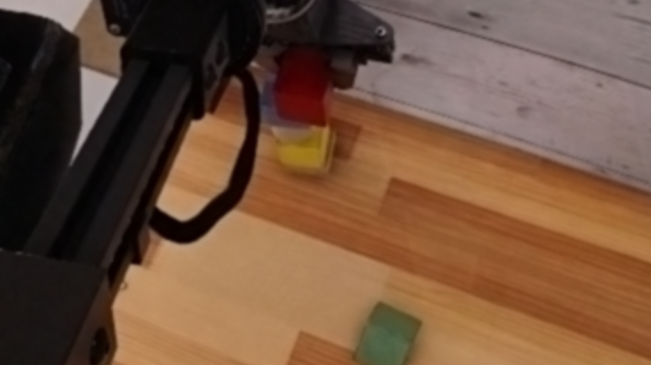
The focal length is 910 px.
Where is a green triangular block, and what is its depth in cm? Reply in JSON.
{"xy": [381, 344], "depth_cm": 54.5}
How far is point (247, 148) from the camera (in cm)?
32.7
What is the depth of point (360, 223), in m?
0.601
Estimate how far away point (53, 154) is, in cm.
93.6
